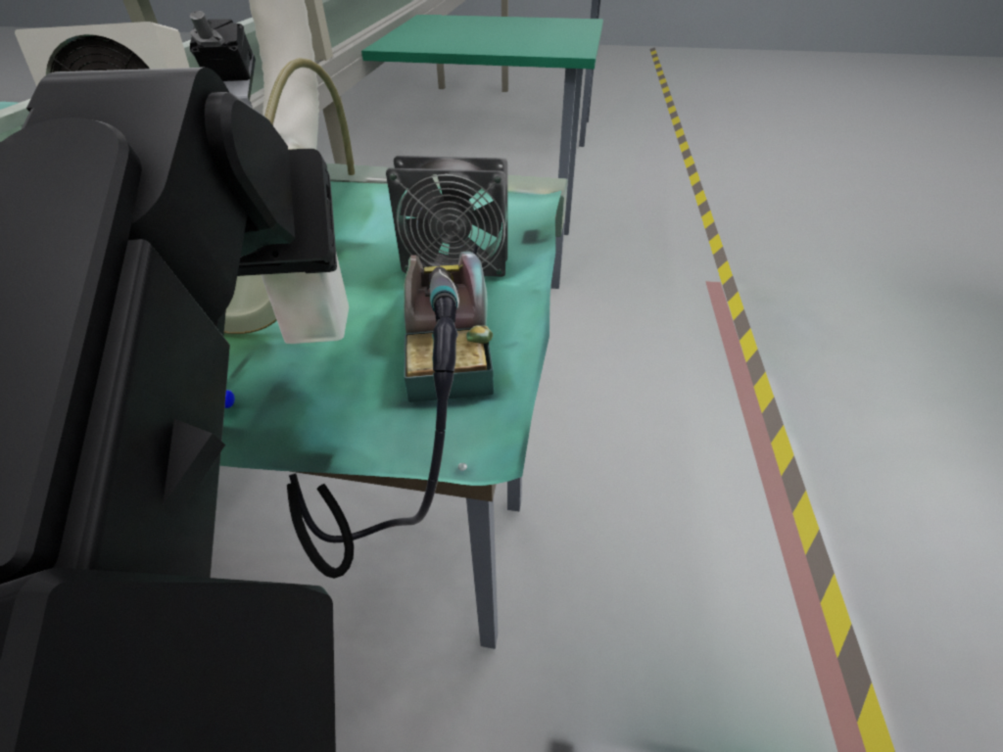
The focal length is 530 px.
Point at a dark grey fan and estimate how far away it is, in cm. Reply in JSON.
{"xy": [443, 210], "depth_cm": 57.2}
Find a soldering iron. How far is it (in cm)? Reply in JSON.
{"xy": [437, 279], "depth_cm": 42.8}
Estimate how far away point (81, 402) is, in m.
0.13
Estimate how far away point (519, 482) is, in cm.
116.8
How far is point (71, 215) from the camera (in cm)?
15.4
